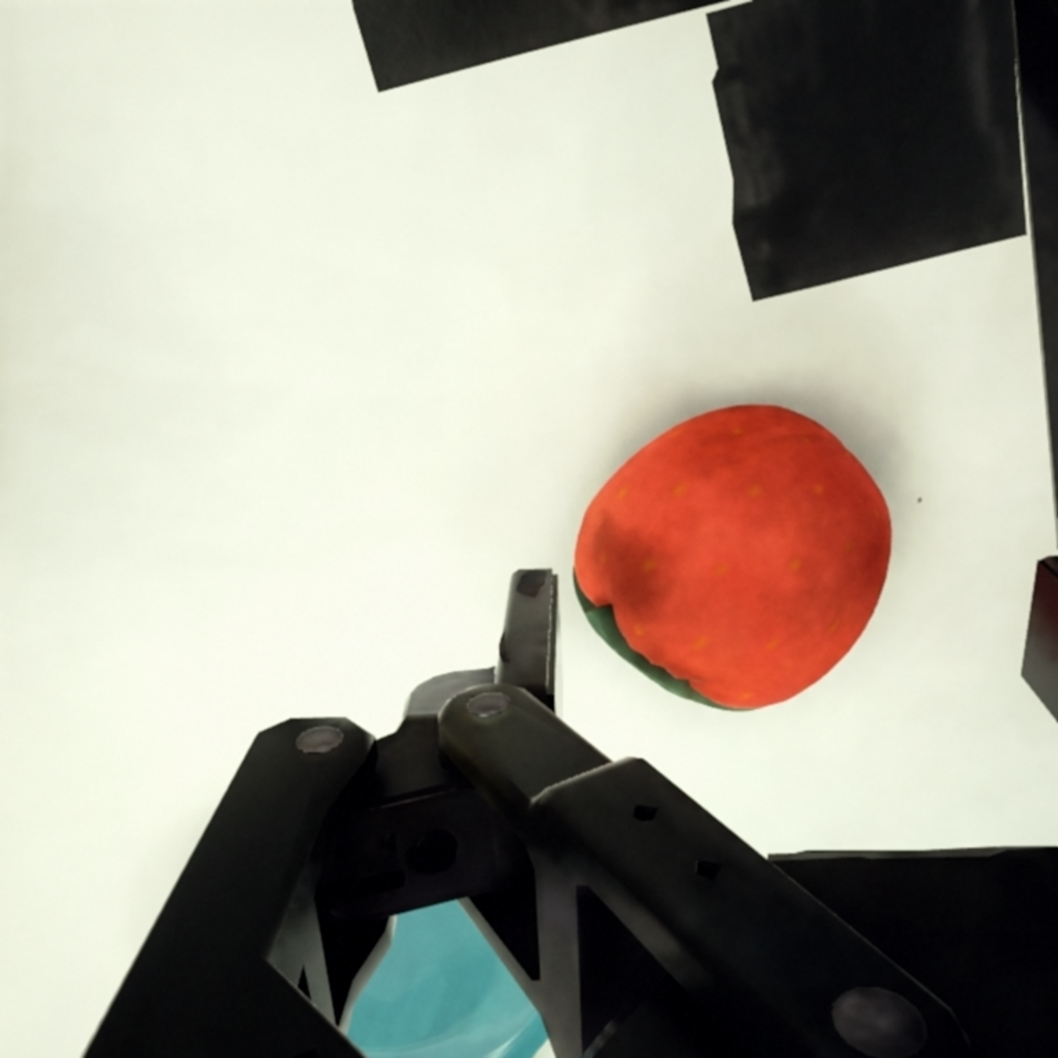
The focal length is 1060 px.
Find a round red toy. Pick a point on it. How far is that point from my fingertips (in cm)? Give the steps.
Where the fingertips would meet: pixel (779, 597), depth ≈ 17.1 cm
Round red toy: pixel (697, 577), depth ≈ 17.0 cm
Forward = object depth − fingertip depth = 17.0 − 17.1 = -0.1 cm
Right of the fingertips ≈ -1.3 cm
Down from the fingertips ≈ -0.3 cm
Straight-line distance = √(forward² + right² + down²) = √((-0.1)² + (-1.3)² + (-0.3)²) = 1.3 cm
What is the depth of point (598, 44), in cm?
18.3
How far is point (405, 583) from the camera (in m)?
0.222
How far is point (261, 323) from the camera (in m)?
0.202
